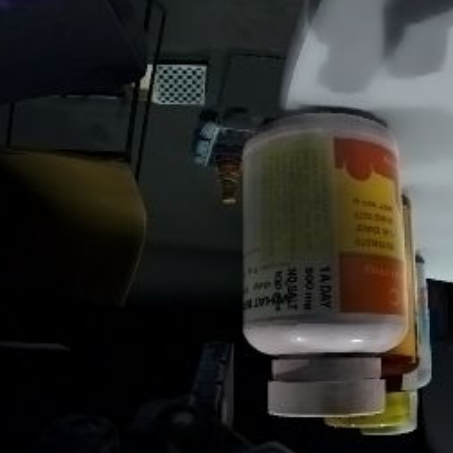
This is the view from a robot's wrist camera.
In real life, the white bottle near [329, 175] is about 77 millimetres long.
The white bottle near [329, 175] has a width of 53 millimetres.
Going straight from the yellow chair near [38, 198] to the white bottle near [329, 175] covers 1347 millimetres.
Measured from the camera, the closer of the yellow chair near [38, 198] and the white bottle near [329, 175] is the white bottle.
